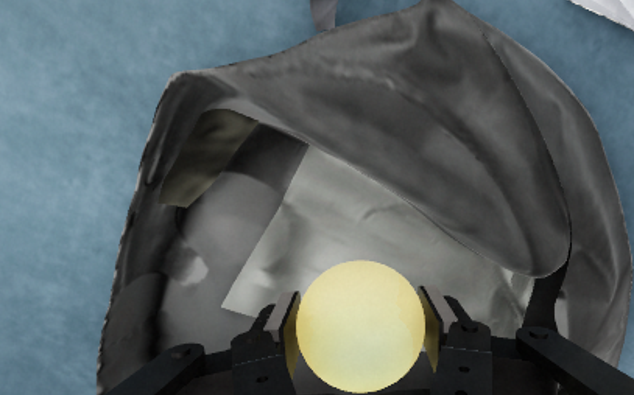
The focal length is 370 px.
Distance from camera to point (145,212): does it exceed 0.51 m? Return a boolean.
false
